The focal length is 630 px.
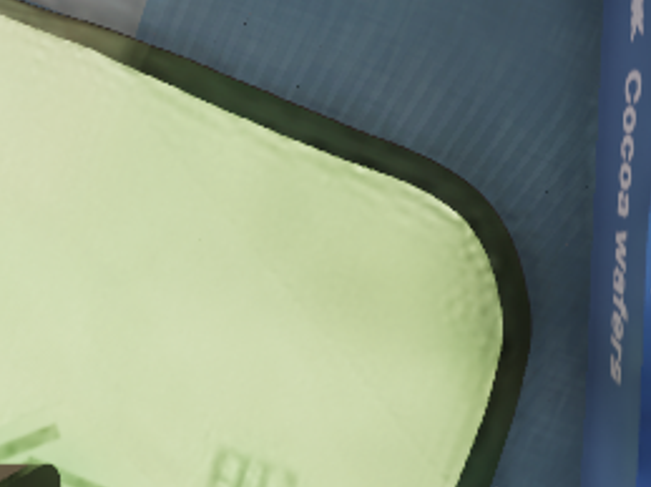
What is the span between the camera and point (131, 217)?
0.18 metres

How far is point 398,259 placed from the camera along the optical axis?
0.17 metres

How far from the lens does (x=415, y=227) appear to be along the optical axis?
16.9 centimetres

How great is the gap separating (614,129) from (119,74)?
0.13 meters

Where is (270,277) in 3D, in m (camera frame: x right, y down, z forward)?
(-0.014, 0.008, 0.176)

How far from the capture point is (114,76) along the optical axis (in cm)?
16.9

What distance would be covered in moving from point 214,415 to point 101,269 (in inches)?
1.97

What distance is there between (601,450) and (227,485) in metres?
0.10

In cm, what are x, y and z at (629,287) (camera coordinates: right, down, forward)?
(6.8, 1.0, 13.5)

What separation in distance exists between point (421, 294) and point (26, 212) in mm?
107

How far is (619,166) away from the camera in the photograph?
0.464 ft

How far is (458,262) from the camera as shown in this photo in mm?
170

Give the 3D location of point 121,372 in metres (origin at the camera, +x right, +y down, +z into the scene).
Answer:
(-0.053, 0.033, 0.186)

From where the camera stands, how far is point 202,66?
16.7 cm

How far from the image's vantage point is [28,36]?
0.17 m

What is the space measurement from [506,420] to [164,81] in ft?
0.43

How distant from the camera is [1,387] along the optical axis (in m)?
0.19
